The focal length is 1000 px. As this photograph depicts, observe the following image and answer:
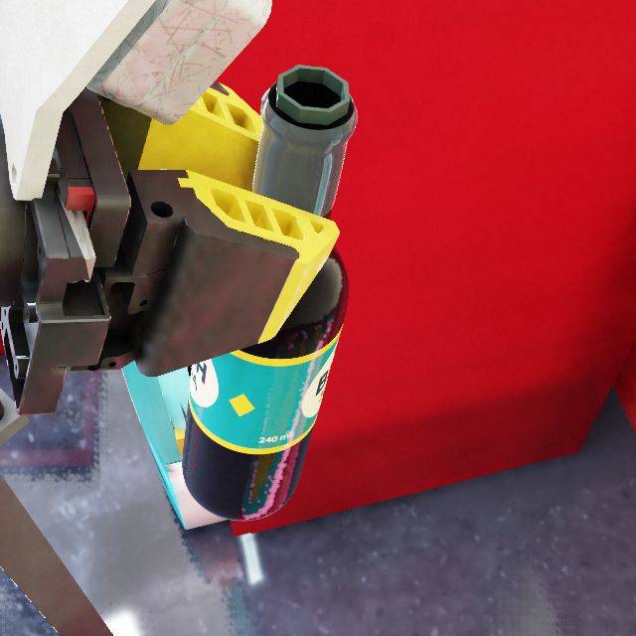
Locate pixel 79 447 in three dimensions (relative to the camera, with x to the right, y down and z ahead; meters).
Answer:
(-0.374, 0.203, 1.570)

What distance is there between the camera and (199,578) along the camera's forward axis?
1457mm

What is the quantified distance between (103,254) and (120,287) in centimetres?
2.2

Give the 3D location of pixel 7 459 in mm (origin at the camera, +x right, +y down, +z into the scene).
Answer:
(-483, 220, 1560)

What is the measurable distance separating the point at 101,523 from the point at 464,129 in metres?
0.933

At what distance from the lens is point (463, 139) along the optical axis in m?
0.838

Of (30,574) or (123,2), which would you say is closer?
(123,2)

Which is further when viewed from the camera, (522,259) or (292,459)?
(522,259)

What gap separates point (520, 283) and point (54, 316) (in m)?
0.862

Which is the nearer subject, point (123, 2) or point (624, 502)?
point (123, 2)

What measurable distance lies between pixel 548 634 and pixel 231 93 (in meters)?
1.255

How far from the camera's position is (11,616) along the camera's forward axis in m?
1.431

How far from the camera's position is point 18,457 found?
5.124 feet

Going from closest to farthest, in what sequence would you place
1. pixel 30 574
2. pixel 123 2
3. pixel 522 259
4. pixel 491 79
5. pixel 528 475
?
1. pixel 123 2
2. pixel 491 79
3. pixel 30 574
4. pixel 522 259
5. pixel 528 475

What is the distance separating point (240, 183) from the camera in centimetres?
32.5

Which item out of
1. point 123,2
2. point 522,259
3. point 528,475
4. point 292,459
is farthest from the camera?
point 528,475

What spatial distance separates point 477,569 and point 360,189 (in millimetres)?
793

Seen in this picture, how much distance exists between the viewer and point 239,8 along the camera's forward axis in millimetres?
220

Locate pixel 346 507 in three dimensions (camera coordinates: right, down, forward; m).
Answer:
(0.042, 0.280, 1.480)

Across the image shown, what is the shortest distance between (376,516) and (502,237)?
0.655 meters

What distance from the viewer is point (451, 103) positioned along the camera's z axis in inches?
31.37

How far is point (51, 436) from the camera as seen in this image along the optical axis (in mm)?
1580

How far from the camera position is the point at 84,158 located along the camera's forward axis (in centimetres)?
25.2
